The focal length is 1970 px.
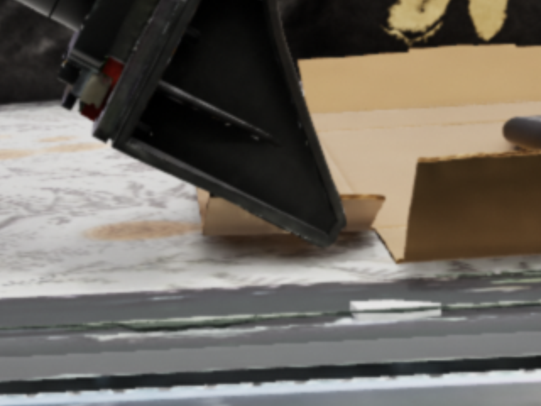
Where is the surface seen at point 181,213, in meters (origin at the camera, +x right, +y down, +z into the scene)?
(-0.033, 0.004, 0.745)

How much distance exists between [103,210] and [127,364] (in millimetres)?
268

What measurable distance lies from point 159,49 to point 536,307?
0.138 metres

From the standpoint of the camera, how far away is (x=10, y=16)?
109.5 cm

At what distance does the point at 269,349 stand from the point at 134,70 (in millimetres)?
120

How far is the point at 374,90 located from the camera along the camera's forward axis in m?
1.023

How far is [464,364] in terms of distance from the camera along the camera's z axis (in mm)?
513

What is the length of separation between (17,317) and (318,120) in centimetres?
41.9

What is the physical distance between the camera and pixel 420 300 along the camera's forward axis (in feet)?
1.865

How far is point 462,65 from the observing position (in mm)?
1044

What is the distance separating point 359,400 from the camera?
1.514 ft

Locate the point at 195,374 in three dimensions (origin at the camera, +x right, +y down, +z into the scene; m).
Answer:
(-0.020, 0.045, 0.516)

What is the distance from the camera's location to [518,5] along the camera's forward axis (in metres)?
1.126

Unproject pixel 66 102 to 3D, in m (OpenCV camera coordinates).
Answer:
(-0.065, -0.032, 0.629)

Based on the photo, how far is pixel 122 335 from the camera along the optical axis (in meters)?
0.538

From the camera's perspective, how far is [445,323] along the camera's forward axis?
20.89 inches
